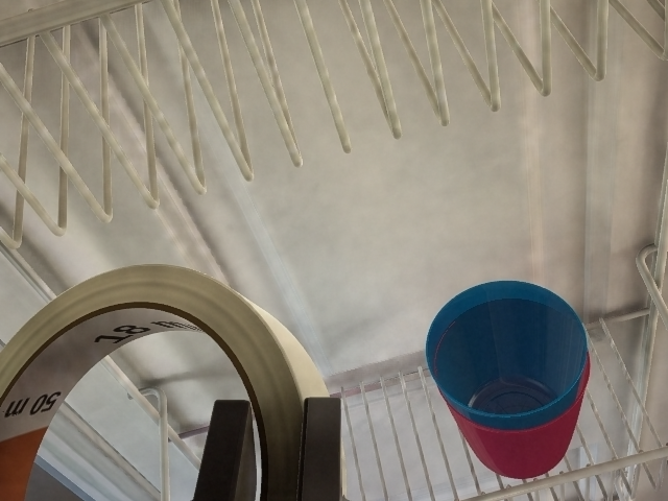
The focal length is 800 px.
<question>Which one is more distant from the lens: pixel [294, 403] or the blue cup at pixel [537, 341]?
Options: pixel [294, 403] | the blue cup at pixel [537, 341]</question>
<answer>the blue cup at pixel [537, 341]</answer>
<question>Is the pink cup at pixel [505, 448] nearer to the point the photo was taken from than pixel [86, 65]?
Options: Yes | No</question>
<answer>No</answer>
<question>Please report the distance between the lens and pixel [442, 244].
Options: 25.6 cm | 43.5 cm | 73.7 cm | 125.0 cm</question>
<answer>43.5 cm</answer>
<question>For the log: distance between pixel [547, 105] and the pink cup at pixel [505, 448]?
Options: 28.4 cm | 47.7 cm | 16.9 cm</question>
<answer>16.9 cm</answer>
